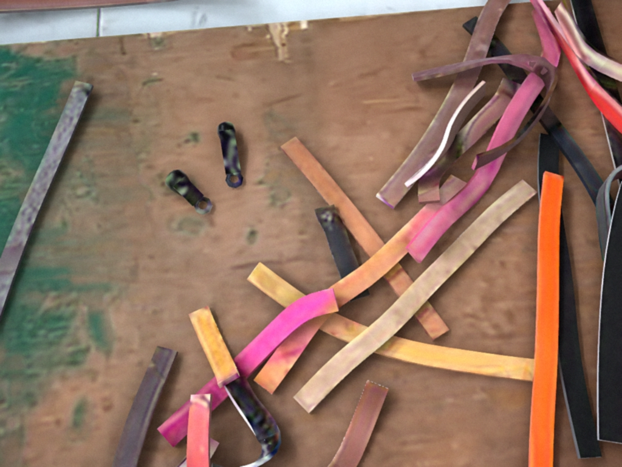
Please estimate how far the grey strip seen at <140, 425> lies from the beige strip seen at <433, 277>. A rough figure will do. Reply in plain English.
About 13 centimetres, straight-line.
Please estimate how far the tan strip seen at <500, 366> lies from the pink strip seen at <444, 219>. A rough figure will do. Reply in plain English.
About 7 centimetres, straight-line.
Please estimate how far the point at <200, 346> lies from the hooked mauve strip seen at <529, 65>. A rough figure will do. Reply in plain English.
About 20 centimetres, straight-line.
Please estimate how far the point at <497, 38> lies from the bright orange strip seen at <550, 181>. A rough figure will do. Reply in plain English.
About 8 centimetres, straight-line.
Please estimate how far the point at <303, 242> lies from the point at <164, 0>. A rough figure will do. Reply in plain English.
About 16 centimetres, straight-line.
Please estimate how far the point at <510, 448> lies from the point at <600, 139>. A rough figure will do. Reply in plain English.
About 15 centimetres, straight-line.
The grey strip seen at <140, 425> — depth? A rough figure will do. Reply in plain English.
25 centimetres or so.
